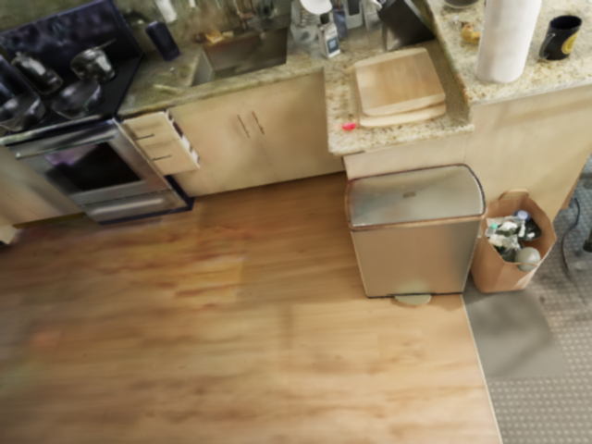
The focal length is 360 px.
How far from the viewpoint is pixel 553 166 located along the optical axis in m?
1.40

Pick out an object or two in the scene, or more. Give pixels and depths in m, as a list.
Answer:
- white paper towel roll (510, 55): 1.050 m
- knife block (412, 30): 1.505 m
- black mug (551, 48): 1.102 m
- light wooden cutting board (440, 111): 1.263 m
- pedal bin (403, 217): 1.296 m

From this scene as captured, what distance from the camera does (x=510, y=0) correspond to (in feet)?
3.08

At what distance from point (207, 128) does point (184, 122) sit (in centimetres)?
12.6

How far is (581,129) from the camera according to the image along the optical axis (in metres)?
1.25

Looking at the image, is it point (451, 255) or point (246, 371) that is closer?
point (451, 255)

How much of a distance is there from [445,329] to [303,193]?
3.876 ft

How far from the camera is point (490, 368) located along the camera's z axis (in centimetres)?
153.6

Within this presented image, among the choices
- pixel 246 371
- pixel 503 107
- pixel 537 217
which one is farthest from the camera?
pixel 246 371

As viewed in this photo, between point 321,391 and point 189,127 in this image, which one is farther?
point 189,127

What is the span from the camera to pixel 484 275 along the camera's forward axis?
5.311 feet

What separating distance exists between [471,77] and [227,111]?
3.928 ft

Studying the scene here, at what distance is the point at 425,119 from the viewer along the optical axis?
1277 mm

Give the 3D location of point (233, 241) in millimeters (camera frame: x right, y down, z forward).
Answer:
(-402, 128, 2298)

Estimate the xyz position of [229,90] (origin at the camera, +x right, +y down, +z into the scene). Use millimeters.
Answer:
(-325, -648, 1752)

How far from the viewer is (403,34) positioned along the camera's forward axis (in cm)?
152.1

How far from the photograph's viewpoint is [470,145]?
1.32 metres

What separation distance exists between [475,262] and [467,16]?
105.4 cm
